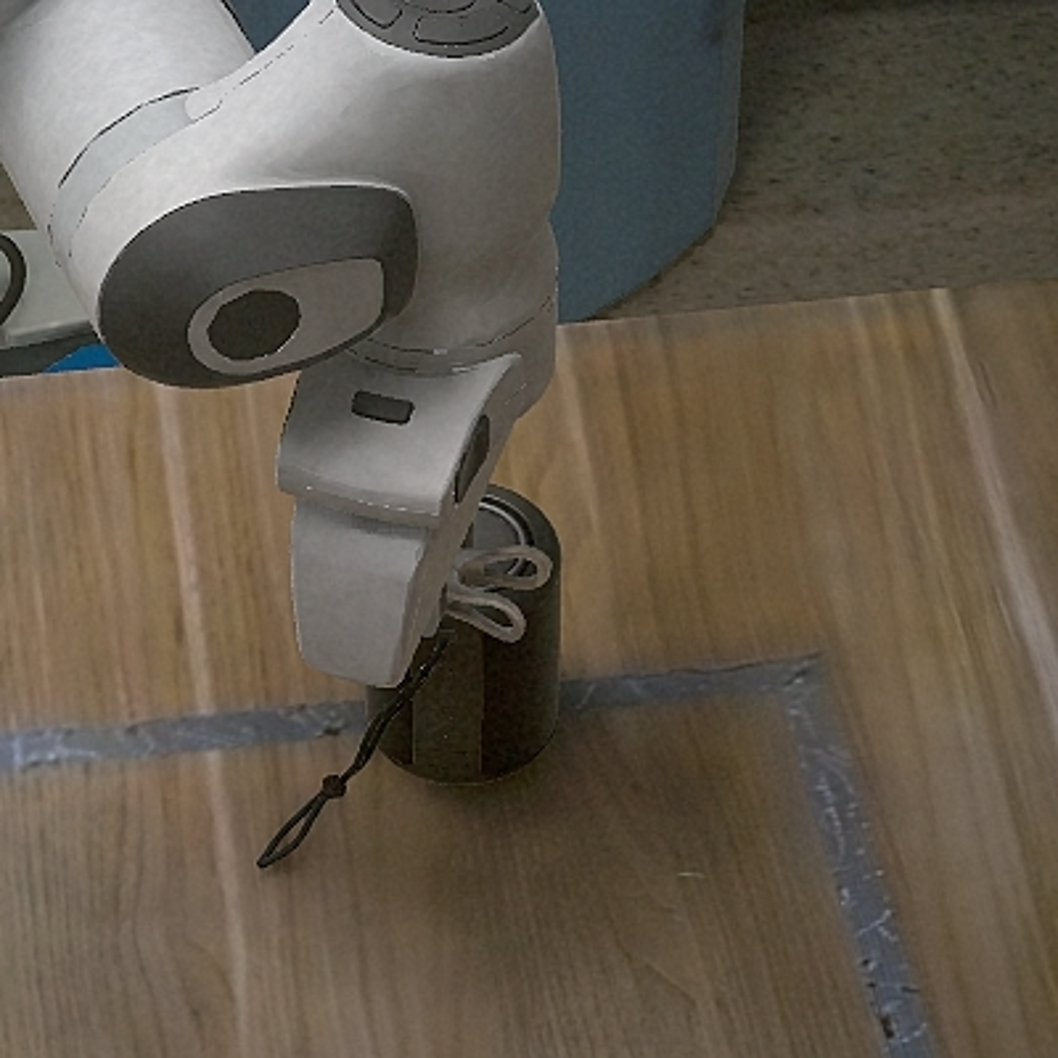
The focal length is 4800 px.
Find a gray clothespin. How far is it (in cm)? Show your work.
Pixel: (469, 562)
Opposite edges: (475, 626), (512, 544)
Size in pixels = √((512 - 475)² + (626 - 544)²) = 90 px
Actual size ≈ 3.4 cm
Distance from the camera = focal length × actual size / size in pixels = 4800 × 3.4 / 90 = 181.3 cm
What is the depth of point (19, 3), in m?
1.643
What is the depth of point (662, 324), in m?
2.121
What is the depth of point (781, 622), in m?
1.994
